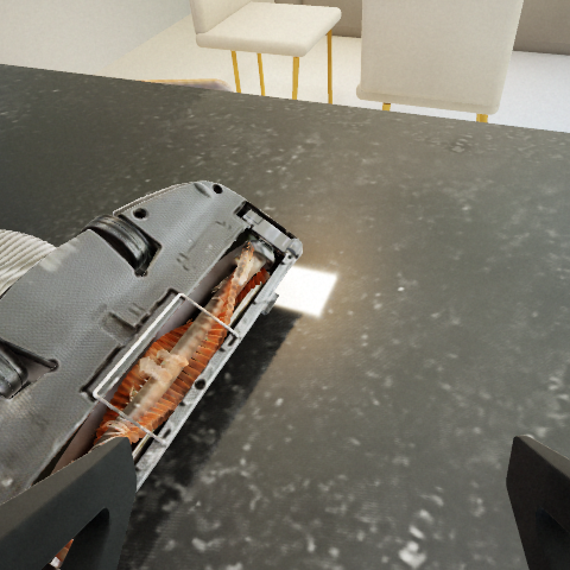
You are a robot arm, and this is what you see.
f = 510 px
To bring the tool in line with the spot at pixel column 159, row 202, nudge it left.
Comparing distances from the fingertips to the spot at pixel column 122, row 191 and to the spot at pixel column 546, row 422, the shorter one belongs to the spot at pixel column 546, row 422.
Looking down the gripper's axis, the fingertips are behind the spot at pixel column 159, row 202 by 23.0cm.
